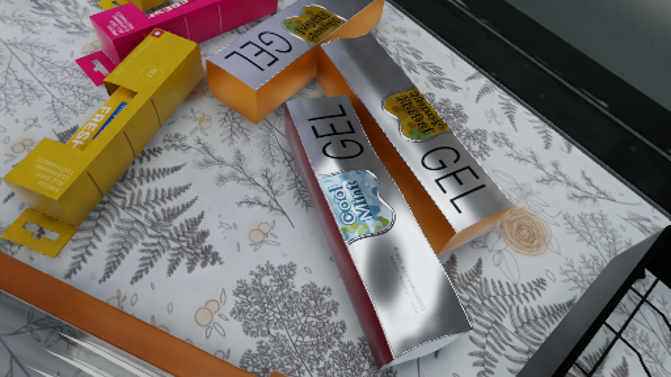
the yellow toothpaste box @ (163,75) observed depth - 0.29 meters.
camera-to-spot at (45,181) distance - 0.24 meters.
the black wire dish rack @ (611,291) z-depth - 0.22 meters.
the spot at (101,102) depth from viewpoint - 0.32 meters.
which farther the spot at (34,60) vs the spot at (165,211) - The spot at (34,60).
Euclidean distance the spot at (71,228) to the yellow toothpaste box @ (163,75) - 0.12 meters.
